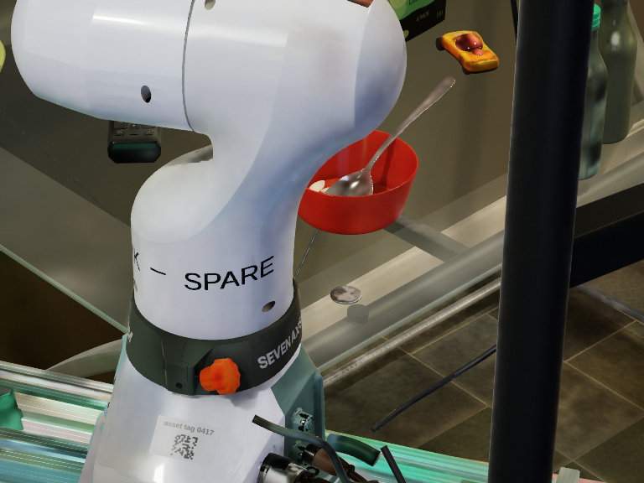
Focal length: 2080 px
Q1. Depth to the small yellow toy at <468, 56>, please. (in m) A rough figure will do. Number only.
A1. 2.0

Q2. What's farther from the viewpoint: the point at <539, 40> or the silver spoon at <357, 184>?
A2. silver spoon at <357, 184>

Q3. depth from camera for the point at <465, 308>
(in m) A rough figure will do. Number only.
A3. 3.0

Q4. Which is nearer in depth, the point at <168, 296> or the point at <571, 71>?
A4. point at <571, 71>

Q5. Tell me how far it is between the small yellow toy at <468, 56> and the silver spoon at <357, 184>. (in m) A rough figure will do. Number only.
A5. 0.3

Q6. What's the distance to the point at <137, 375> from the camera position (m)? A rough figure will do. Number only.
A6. 1.4

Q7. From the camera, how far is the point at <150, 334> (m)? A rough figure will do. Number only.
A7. 1.4

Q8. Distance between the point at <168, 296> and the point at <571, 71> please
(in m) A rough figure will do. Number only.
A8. 0.5

